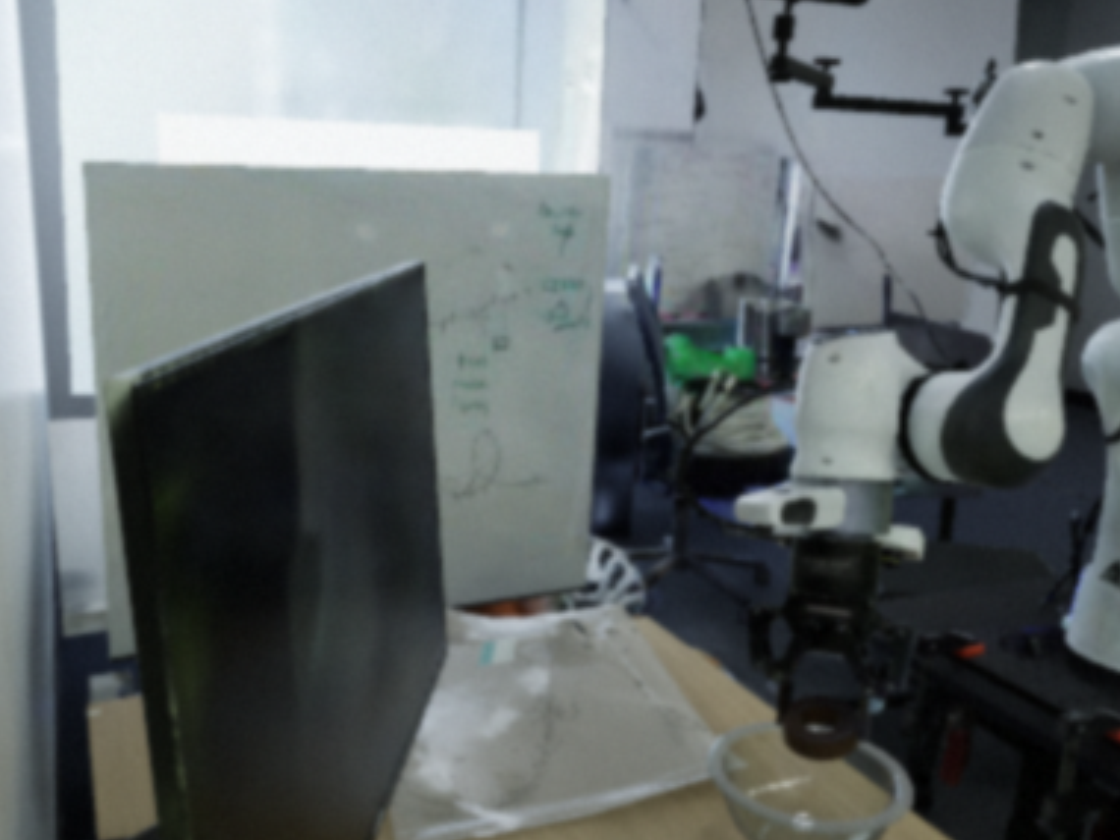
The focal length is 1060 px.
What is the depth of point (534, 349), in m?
1.522
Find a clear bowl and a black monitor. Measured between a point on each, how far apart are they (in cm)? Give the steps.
Clear bowl: pixel (800, 835), depth ~ 89.1 cm
Black monitor: pixel (337, 517), depth ~ 60.9 cm
Difference in the image plane ~ 44.8 cm
Depth difference = 89.1 - 60.9 = 28.2 cm
Distance = sqrt(difference in the image plane**2 + depth difference**2) = sqrt(44.8**2 + 28.2**2) = 52.9 cm
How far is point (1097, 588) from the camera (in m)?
1.231
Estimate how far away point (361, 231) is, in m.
1.369
